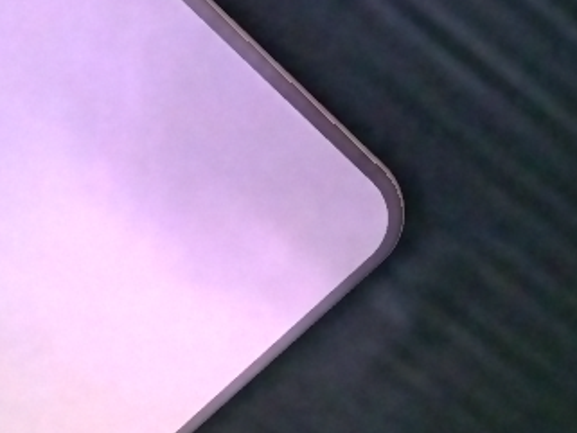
the spot at 169,387 distance to camera = 19.5 centimeters
depth reading for the spot at 164,105 = 18.2 centimeters
depth reading for the spot at 401,119 = 18.8 centimeters
depth at the spot at 221,430 = 20.5 centimeters
the spot at 196,20 depth value = 17.8 centimeters
viewer distance to the spot at 65,306 = 19.2 centimeters
